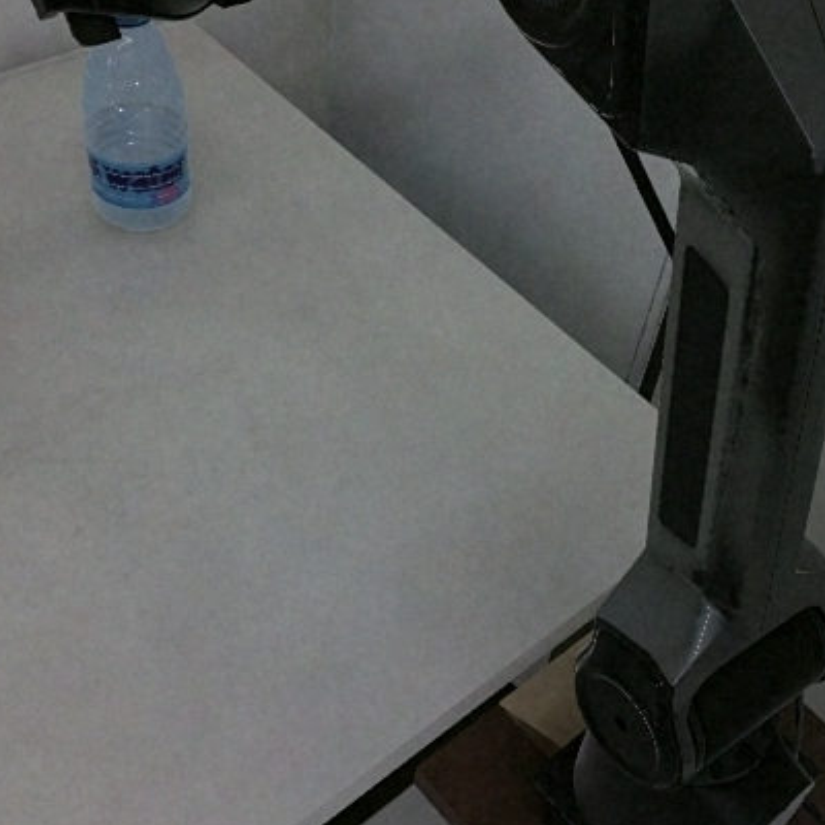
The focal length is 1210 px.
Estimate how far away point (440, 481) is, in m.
0.701
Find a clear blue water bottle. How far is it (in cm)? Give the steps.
Location: (137, 155)
Opposite edges: (83, 132), (187, 119)
Size in the image = √((187 - 83)² + (132 - 119)²) = 105 px
Real size ≈ 6.5 cm
Distance = focal length · real size / size in the image = 1210 · 6.5 / 105 = 74.9 cm
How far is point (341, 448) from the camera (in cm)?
70.8
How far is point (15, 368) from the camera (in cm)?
71.7
